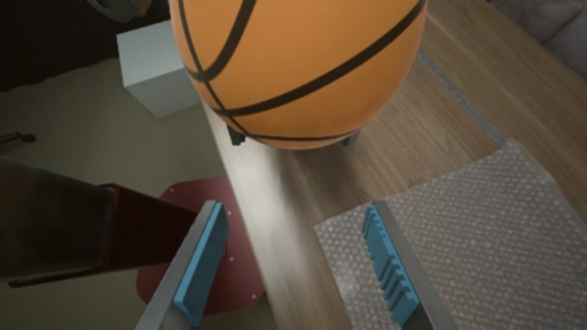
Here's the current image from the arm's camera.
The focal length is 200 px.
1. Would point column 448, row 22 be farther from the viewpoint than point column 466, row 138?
yes
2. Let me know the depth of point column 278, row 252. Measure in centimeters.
30
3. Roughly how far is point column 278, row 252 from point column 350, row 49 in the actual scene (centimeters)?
29
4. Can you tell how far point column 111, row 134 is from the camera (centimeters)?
134
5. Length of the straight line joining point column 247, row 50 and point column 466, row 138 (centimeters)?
45
